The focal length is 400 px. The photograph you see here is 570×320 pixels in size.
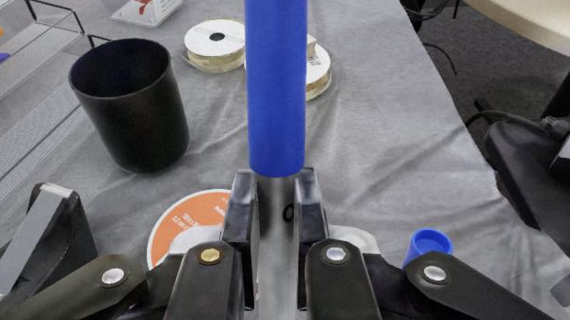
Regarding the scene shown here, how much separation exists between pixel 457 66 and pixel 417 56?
51.40 inches

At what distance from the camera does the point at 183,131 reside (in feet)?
1.23

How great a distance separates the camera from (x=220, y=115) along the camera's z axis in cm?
44.0

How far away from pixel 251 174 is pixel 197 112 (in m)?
0.34

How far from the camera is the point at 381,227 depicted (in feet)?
1.12

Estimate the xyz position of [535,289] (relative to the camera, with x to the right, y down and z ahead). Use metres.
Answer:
(0.186, 0.096, 0.298)

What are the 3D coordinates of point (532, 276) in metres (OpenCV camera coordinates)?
(0.189, 0.089, 0.305)

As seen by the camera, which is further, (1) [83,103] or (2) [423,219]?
(2) [423,219]

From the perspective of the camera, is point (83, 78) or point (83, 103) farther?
point (83, 78)

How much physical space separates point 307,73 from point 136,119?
20.4 centimetres

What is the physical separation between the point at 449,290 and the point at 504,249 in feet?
0.98

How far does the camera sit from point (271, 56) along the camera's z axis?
92mm

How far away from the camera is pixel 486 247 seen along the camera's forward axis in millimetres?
329

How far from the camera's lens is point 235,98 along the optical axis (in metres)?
0.46

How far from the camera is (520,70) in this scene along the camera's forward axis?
1637 mm

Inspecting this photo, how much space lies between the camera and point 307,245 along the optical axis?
0.294ft

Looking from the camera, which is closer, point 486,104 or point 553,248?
point 553,248
